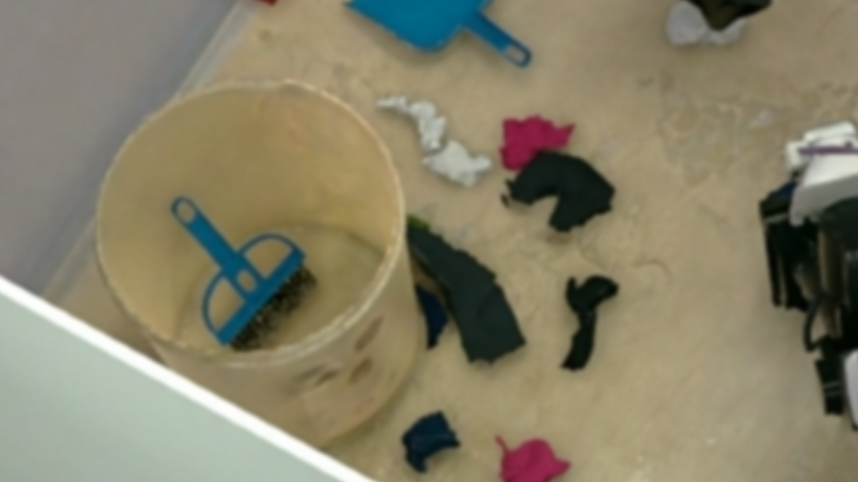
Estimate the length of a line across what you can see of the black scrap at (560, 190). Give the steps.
Physical span ~ 8.4 cm
Edge pixels: (520, 171), (608, 213)
Span in pixels = sqrt((608 - 520)**2 + (213 - 171)**2) = 98 px
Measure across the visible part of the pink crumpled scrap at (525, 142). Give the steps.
Physical span ~ 5.9 cm
Edge pixels: (500, 146), (570, 136)
Span in pixels = sqrt((570 - 500)**2 + (146 - 136)**2) = 71 px
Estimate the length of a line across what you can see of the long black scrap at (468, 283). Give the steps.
Physical span ~ 4.9 cm
Edge pixels: (443, 297), (492, 271)
Span in pixels = sqrt((492 - 443)**2 + (297 - 271)**2) = 55 px
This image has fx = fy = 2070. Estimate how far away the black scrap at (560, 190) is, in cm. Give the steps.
Depth = focal length * physical span / span in pixels = 2070 * 8.4 / 98 = 177.4 cm
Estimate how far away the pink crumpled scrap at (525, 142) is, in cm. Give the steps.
Depth = focal length * physical span / span in pixels = 2070 * 5.9 / 71 = 172.0 cm
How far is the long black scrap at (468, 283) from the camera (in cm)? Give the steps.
Depth = focal length * physical span / span in pixels = 2070 * 4.9 / 55 = 184.4 cm
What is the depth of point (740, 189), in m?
1.750
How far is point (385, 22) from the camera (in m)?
1.865
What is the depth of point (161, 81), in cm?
188.4
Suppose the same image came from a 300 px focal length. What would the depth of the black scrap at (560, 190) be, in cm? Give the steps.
Depth = focal length * physical span / span in pixels = 300 * 8.4 / 98 = 25.7 cm
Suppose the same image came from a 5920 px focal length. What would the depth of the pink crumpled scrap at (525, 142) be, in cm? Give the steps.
Depth = focal length * physical span / span in pixels = 5920 * 5.9 / 71 = 491.9 cm
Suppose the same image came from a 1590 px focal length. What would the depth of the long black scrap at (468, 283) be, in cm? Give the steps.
Depth = focal length * physical span / span in pixels = 1590 * 4.9 / 55 = 141.7 cm
